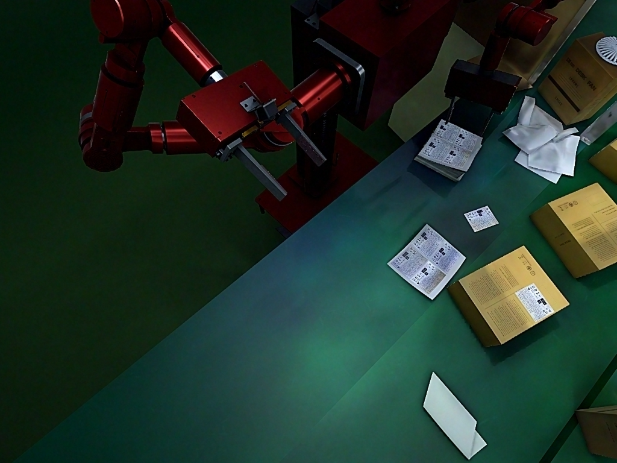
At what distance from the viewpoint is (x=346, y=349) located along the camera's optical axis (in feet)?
2.96

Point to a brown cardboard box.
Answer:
[588,233]

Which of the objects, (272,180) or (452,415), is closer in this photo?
(272,180)

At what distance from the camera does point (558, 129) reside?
3.908ft

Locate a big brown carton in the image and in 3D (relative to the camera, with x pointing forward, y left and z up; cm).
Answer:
[578,96], at (112.6, -85.9, 42.9)

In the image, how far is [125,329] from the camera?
165.7cm

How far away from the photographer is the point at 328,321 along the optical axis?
93.2 cm

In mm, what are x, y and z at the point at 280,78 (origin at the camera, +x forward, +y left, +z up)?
(2296, 182, 996)

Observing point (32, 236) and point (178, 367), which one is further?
point (32, 236)

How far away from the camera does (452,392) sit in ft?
2.84

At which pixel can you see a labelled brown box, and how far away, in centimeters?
(516,307), 86.2 centimeters

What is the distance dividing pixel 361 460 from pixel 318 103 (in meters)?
0.80

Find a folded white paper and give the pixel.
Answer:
(445,402)

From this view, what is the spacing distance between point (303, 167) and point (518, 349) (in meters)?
1.07

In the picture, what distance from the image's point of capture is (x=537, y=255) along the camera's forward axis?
101.0 centimetres

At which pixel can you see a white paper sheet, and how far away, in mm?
[564,154], 1136 mm

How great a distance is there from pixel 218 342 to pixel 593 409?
0.92 meters

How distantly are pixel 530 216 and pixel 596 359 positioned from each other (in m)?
0.41

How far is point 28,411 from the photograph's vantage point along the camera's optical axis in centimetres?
151.8

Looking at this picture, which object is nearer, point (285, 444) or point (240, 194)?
point (285, 444)

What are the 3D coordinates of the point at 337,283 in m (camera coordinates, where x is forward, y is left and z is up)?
(0.974, -0.079, -0.142)

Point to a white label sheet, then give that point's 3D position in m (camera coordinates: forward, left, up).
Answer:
(409, 264), at (0.990, -0.283, -0.092)

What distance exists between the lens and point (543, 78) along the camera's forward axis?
128.3 centimetres
